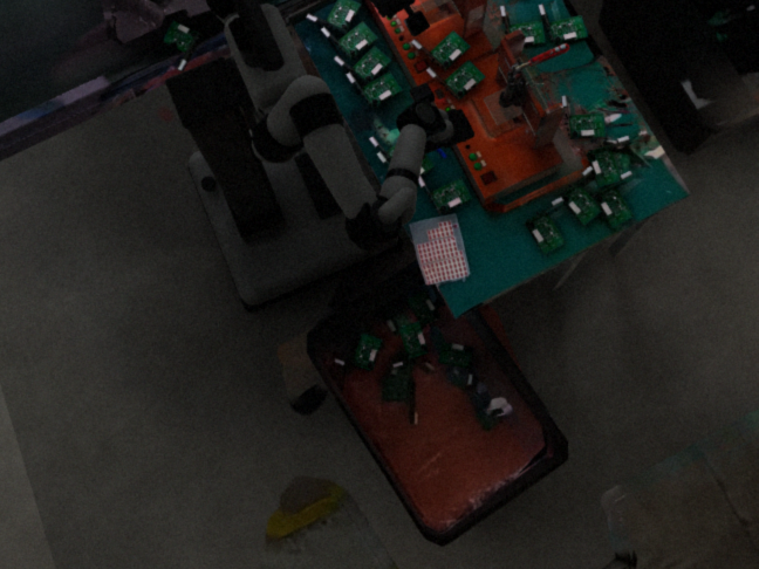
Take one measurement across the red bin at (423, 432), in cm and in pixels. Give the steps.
Physical size ≈ 62.6 cm
Opposite edges: (372, 288), (509, 502)
Size in the image = √((509 - 372)² + (502 - 288)²) = 254 px
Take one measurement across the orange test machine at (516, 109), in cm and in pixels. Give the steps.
Physical size ≈ 30.6 cm
Opposite edges: (490, 56), (549, 174)
Size in the image = √((549 - 490)² + (174 - 56)²) = 132 px
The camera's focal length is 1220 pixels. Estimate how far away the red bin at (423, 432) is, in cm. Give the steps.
Depth = focal length × physical size / size in the image = 1220 × 62.6 / 254 = 300.7 cm
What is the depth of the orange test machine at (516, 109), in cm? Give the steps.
Depth = focal length × physical size / size in the image = 1220 × 30.6 / 132 = 282.8 cm
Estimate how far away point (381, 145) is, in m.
2.830
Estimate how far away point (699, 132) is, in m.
3.266
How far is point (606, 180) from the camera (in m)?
2.796
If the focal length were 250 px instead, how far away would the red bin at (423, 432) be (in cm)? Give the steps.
Depth = focal length × physical size / size in the image = 250 × 62.6 / 254 = 61.6 cm
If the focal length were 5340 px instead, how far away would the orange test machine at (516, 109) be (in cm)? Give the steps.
Depth = focal length × physical size / size in the image = 5340 × 30.6 / 132 = 1237.9 cm
